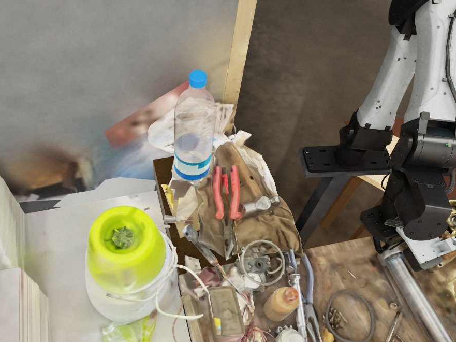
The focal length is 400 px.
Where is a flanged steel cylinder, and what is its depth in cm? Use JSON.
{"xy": [409, 283], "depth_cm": 77.0}
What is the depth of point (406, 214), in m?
0.594
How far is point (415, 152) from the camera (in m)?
0.582
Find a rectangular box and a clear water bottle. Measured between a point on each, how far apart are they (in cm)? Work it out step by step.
Rectangular box: pixel (229, 304), depth ~ 73.8 cm
Clear water bottle: pixel (201, 104), depth ~ 72.5 cm
Difference in the image plane ~ 36.6 cm
Depth difference = 73.8 - 72.5 = 1.3 cm
Total distance = sqrt(difference in the image plane**2 + depth difference**2) = sqrt(36.6**2 + 1.3**2) = 36.6 cm
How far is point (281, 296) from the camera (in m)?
0.719
